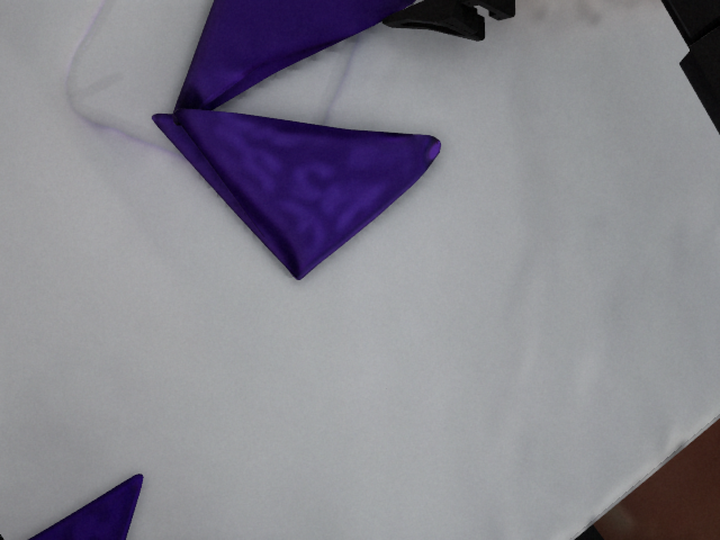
range to pixel (474, 20): 87.7 centimeters.
measured depth of pixel (338, 11): 91.0 centimeters.
pixel (361, 25) distance from viewpoint: 91.3 centimeters.
pixel (339, 172)–pixel (338, 11) distance: 13.2 centimeters.
pixel (318, 44) distance from viewpoint: 90.8 centimeters.
pixel (295, 183) depth (from camera): 88.8 centimeters.
pixel (405, 190) depth (from camera): 90.8 centimeters.
